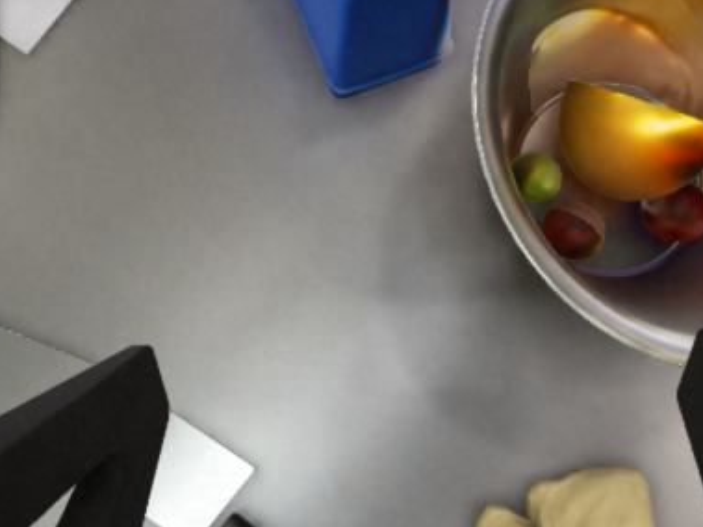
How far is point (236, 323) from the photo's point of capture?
0.923ft

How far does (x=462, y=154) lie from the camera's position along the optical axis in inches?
11.33

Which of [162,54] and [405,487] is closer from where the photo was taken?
[405,487]

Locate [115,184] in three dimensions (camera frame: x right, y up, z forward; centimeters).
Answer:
(-11.4, 3.8, 28.9)

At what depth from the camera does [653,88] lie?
28.3 centimetres

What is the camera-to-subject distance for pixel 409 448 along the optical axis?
0.274 meters

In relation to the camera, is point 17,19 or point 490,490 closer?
point 490,490

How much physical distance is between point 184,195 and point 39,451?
23.7 cm

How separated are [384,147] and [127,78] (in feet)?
0.432

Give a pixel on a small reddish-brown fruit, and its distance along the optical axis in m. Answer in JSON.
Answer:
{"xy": [566, 225], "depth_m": 0.255}

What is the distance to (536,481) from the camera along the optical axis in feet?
0.892

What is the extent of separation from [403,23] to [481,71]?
0.075 meters

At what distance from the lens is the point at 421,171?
287 millimetres

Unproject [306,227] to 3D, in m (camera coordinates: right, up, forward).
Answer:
(-0.022, 0.018, 0.285)

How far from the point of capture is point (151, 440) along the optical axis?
0.284 ft

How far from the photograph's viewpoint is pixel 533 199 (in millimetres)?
268

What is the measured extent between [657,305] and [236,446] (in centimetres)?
20.2
